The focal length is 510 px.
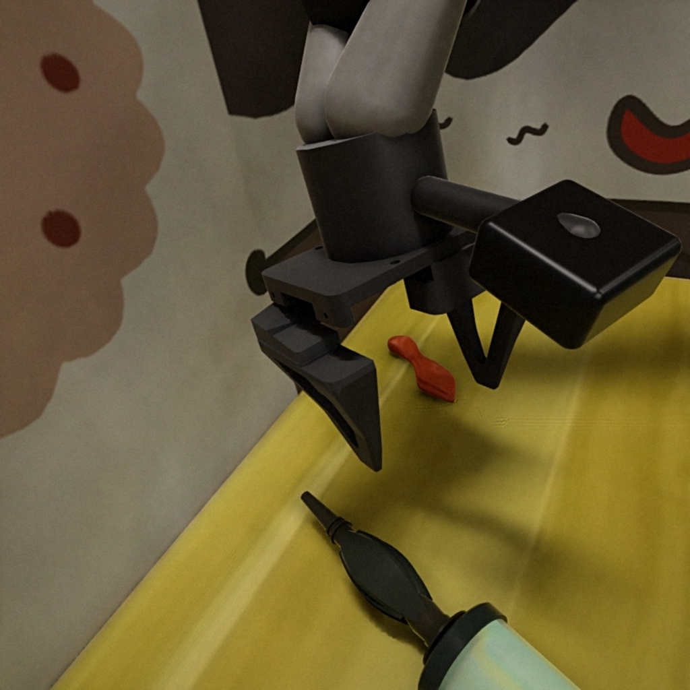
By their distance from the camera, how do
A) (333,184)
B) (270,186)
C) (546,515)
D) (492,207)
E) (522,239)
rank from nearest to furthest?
(522,239) < (492,207) < (333,184) < (546,515) < (270,186)

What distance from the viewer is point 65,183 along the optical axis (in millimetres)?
219

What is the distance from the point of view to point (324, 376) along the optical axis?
0.189m

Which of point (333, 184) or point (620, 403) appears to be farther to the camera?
point (620, 403)

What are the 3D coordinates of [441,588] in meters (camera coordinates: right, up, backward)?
(0.054, -0.136, -0.287)

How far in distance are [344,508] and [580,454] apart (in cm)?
16.2

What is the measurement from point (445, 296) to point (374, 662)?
0.193 metres

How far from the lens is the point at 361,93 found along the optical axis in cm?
17.2

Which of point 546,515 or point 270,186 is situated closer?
point 546,515

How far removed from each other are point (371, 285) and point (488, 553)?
7.81 inches

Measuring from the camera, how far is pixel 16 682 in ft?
0.856

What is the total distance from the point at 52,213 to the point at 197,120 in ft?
0.308

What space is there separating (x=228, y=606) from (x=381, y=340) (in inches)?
10.40

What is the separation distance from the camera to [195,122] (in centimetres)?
26.9

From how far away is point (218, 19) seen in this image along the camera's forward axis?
27.8cm

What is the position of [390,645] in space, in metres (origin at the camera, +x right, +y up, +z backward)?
(0.024, -0.157, -0.268)

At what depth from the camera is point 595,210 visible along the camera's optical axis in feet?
0.489

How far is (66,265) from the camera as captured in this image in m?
0.230

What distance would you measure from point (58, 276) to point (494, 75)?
39.9 cm

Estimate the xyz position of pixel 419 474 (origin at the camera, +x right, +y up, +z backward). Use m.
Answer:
(0.051, -0.089, -0.352)

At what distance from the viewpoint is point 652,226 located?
0.474 ft

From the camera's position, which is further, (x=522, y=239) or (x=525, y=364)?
(x=525, y=364)

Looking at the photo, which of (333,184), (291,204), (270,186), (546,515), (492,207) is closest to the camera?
(492,207)
